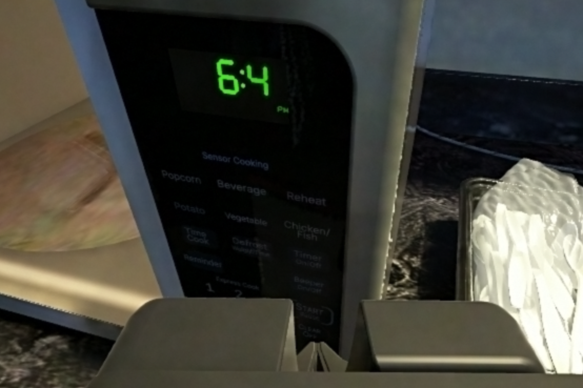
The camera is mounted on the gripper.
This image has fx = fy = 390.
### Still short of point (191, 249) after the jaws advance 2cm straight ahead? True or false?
True

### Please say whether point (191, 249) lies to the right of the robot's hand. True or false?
False

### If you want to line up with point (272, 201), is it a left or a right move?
left

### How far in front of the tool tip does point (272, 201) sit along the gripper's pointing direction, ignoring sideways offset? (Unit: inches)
1

